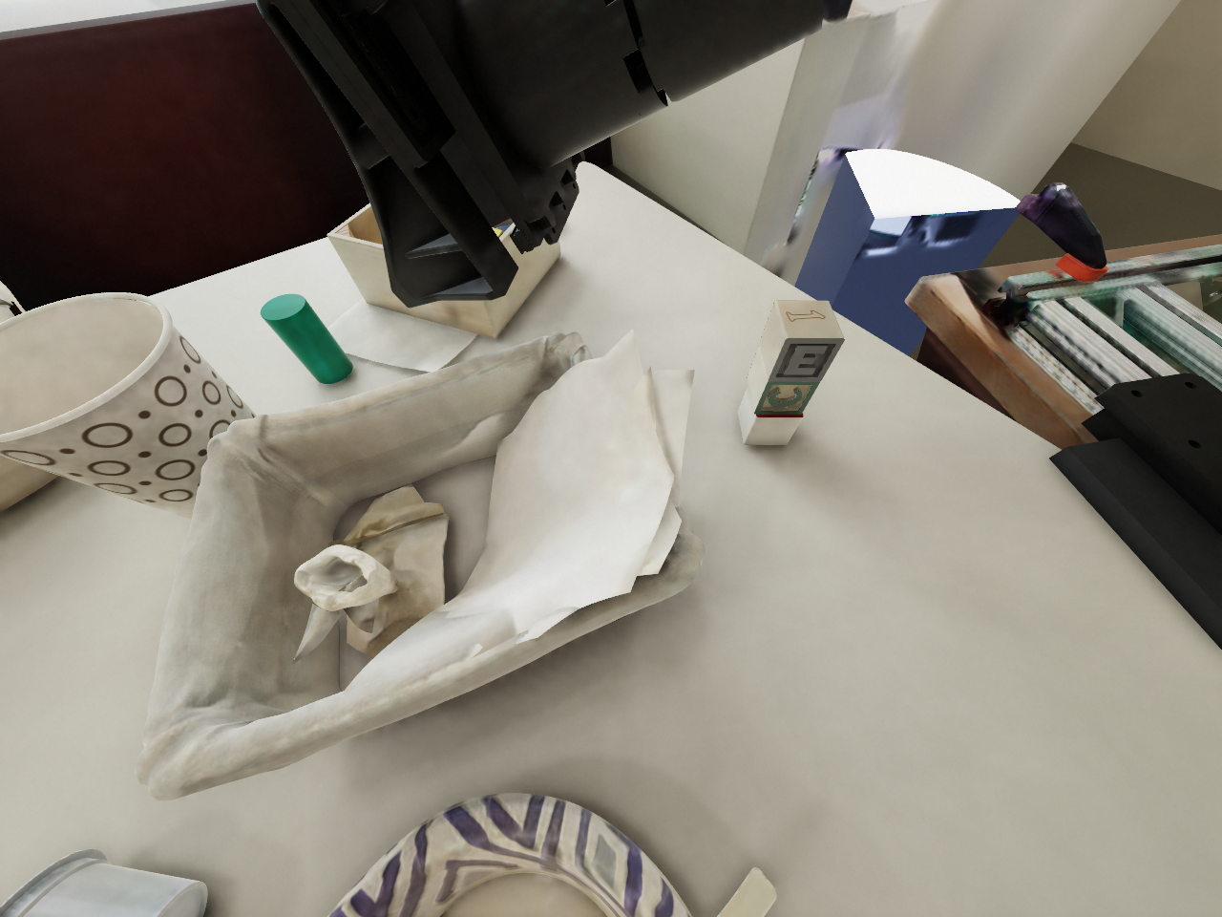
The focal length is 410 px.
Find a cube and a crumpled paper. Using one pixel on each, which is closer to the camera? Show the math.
Cube: at (780, 400), depth ≈ 24.8 cm
Crumpled paper: at (355, 574), depth ≈ 17.8 cm
Compare the depths: 17.8 < 24.8
Closer to the camera: crumpled paper
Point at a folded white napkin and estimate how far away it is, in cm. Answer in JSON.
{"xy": [588, 457], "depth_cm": 17.9}
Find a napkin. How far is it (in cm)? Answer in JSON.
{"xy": [420, 352], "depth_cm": 33.0}
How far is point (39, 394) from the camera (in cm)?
19.8
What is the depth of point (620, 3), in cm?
11.6
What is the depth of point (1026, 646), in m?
0.21
